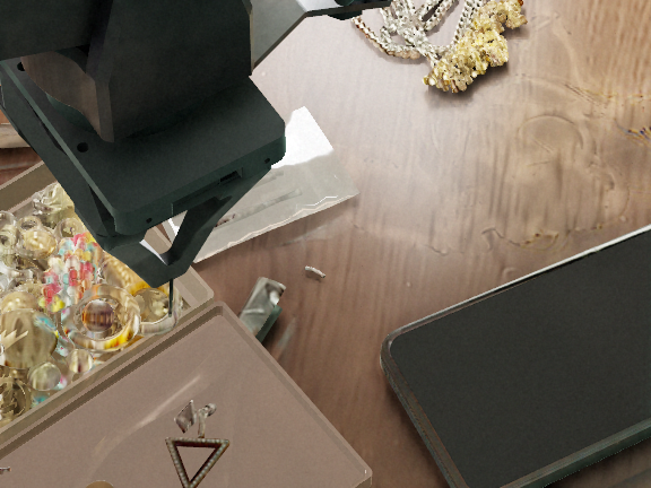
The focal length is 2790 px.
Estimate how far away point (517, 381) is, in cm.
100.5
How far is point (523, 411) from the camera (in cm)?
99.8
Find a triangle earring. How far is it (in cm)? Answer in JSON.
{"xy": [205, 443], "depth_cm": 97.6}
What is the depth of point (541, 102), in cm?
109.5
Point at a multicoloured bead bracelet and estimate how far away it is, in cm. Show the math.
Position in the image: (75, 267)
Edge pixels: (48, 260), (91, 285)
Apparent span = √((91 − 48)² + (285 − 260)²) = 50 px
Physical span ≈ 1.9 cm
Distance from the camera = focal length × physical span / apparent span = 2790 × 1.9 / 50 = 106.0 cm
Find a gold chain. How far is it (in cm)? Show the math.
Position in the image: (463, 55)
Edge pixels: (464, 35), (501, 65)
Apparent span = √((501 − 464)² + (65 − 35)²) = 48 px
Physical span ≈ 2.0 cm
Distance from the camera = focal length × physical span / apparent span = 2790 × 2.0 / 48 = 116.2 cm
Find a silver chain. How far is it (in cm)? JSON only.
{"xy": [384, 45], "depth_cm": 110.6}
